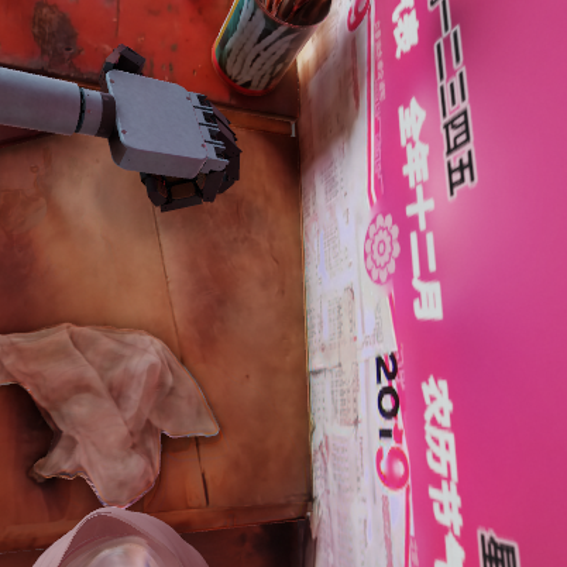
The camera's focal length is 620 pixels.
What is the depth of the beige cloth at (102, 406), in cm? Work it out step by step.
Actual span ~ 20.3 cm
Edge pixels: (53, 325), (152, 487)
Span in the image = sqrt((152 - 53)**2 + (487 - 325)**2) = 190 px
Distance = focal length * actual span / span in the image = 620 * 20.3 / 190 = 66.2 cm
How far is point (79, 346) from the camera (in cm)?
65.4
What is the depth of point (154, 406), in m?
0.675
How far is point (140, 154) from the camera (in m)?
0.574
